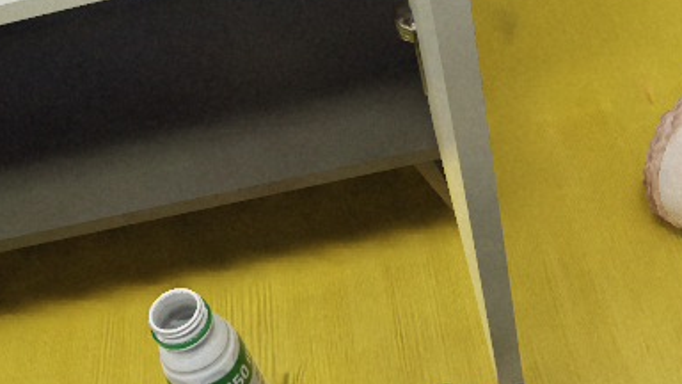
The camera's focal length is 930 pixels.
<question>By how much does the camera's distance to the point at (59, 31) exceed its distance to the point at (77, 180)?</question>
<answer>6.5 inches</answer>
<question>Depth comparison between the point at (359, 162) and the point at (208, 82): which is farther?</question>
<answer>The point at (208, 82)</answer>
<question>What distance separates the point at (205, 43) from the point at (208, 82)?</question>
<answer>2.4 inches</answer>
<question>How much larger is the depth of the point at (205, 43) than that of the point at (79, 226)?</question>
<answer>5.0 inches</answer>
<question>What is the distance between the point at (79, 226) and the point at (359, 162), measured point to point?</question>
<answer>9.4 inches</answer>
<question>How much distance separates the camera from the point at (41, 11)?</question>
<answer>25.0 inches</answer>
